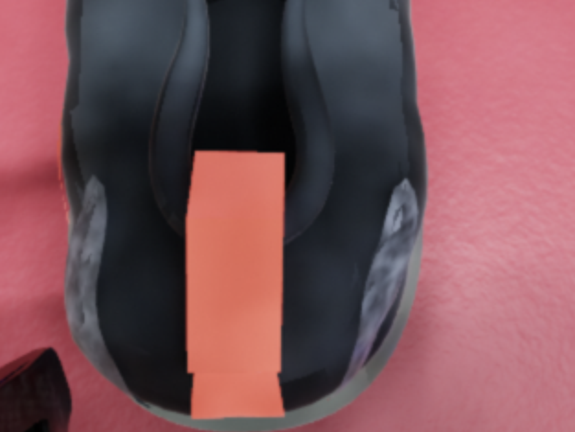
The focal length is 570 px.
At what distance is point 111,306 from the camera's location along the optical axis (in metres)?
0.111

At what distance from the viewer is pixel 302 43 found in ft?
0.369

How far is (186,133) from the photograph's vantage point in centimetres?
11.2

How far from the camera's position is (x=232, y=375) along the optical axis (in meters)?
0.109

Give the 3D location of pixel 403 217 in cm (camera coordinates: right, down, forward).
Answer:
(2.4, 0.0, 11.8)

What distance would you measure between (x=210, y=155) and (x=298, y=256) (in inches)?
1.00

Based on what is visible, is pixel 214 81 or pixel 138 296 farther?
pixel 214 81

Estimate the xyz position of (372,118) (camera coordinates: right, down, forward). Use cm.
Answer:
(1.7, -2.0, 11.7)

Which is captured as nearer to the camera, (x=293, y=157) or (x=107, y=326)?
(x=107, y=326)

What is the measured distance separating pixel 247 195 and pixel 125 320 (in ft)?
0.111

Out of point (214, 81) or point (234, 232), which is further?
point (214, 81)

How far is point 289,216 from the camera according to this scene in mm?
104

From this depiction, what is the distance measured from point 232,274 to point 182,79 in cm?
3.9

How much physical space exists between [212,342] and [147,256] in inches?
0.82

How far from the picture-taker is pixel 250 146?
14.2cm

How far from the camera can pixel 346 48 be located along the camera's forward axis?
0.383ft

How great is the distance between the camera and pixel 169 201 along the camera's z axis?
107 millimetres

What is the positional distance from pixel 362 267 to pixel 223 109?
56mm

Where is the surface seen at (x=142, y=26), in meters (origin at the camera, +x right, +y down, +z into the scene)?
(-0.029, -0.038, 0.117)

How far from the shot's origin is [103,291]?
112 millimetres

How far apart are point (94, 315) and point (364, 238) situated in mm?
55
